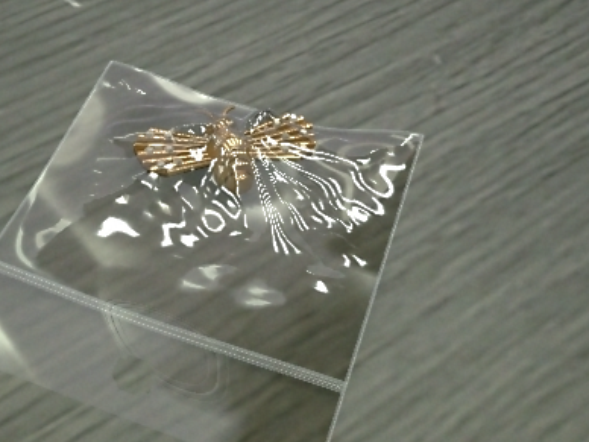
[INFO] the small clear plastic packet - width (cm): 5.6
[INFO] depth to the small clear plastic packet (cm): 16.7
